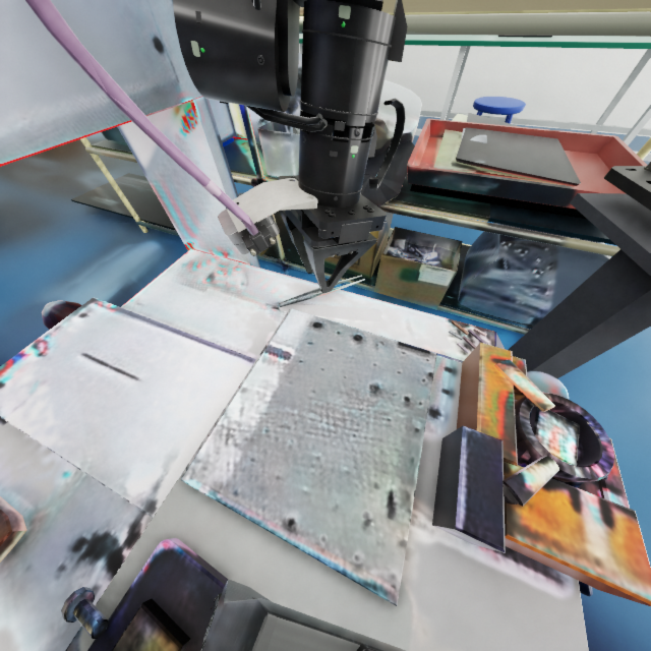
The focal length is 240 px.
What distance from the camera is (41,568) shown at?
16.4 cm

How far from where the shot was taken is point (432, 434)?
17.0 centimetres

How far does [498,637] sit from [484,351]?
0.480 ft

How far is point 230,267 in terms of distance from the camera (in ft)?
1.153

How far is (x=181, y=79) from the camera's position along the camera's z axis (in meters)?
0.197

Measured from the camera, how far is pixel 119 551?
0.168 metres

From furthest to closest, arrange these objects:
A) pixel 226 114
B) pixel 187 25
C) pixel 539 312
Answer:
pixel 539 312 > pixel 226 114 > pixel 187 25

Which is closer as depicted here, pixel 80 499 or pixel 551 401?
pixel 551 401

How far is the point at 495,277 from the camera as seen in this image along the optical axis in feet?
2.904

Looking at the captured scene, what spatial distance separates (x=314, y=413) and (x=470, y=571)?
0.390 ft

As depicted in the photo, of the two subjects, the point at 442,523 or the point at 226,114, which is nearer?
the point at 442,523

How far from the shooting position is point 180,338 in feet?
0.860

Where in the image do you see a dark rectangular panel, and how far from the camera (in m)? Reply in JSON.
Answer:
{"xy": [538, 162], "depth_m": 0.754}

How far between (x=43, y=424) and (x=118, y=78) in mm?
279

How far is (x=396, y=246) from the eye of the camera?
3.532 ft

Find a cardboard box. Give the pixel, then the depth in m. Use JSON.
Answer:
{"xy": [422, 288], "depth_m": 0.991}

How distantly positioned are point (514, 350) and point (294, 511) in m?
0.451

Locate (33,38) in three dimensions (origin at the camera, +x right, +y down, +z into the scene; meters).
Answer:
(-0.153, -0.150, 0.126)

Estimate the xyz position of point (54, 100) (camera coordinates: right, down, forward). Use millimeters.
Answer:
(-156, -130, 138)
